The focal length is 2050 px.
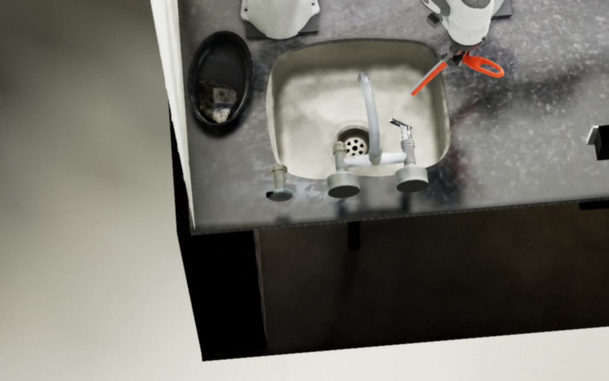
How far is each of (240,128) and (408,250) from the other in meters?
0.988

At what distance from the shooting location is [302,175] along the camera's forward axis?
4.933 m

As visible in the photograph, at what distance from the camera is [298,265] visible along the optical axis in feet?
18.315

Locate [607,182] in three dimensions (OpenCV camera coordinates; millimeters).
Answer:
(693, -18, 4691)

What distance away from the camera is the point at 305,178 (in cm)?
470.8

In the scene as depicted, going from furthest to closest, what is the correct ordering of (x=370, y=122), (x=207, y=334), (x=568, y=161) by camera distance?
(x=207, y=334)
(x=568, y=161)
(x=370, y=122)

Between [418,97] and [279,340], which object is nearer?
[418,97]

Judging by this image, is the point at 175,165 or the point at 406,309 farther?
the point at 406,309

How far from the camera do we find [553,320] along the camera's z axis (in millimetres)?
5508

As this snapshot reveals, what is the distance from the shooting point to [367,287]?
5.554 m

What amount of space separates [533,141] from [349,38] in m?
0.501

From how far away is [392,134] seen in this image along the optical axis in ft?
16.344

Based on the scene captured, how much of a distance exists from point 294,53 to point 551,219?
3.534 ft

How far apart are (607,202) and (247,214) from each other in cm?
83.2

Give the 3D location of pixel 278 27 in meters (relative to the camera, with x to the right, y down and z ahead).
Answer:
(-0.061, -0.381, 4.809)

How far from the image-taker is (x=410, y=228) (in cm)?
561.9

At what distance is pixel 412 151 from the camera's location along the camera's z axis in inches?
179.04

